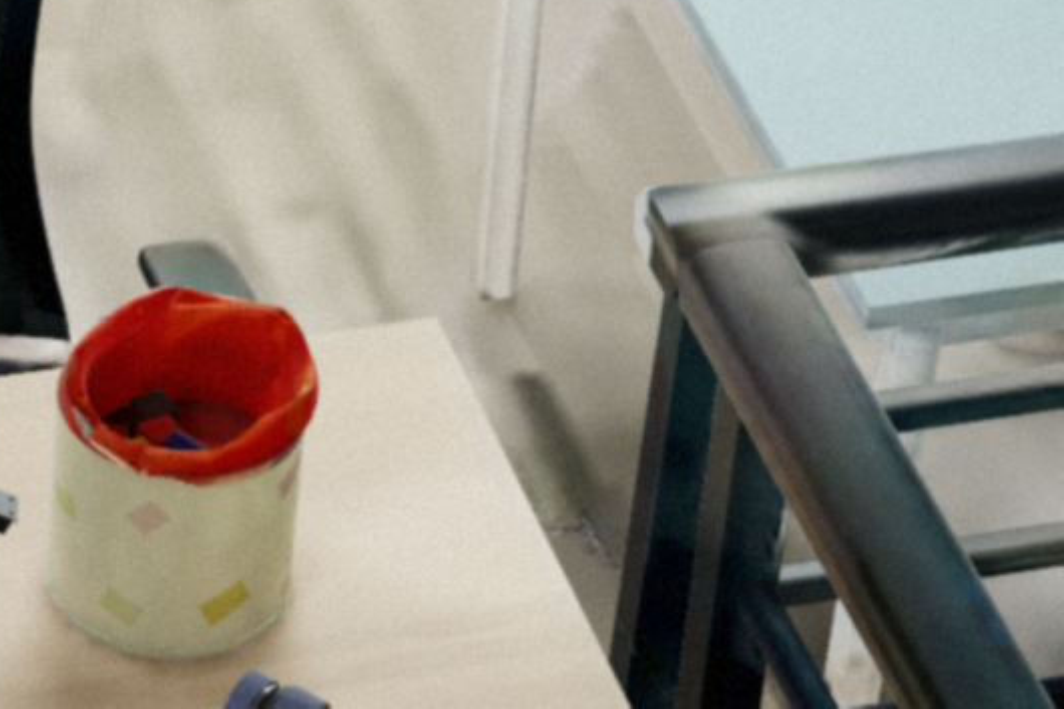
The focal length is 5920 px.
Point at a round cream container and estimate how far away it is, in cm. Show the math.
Location: (223, 553)
Edge pixels: (151, 656), (201, 291)
Size in pixels = √((201 - 151)² + (656 - 291)²) = 368 px
Actual size ≈ 27.9 cm
Depth = focal length × actual size / size in pixels = 5920 × 27.9 / 368 = 448.8 cm
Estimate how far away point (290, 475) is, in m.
4.446
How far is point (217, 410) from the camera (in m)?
4.548
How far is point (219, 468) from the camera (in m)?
4.370
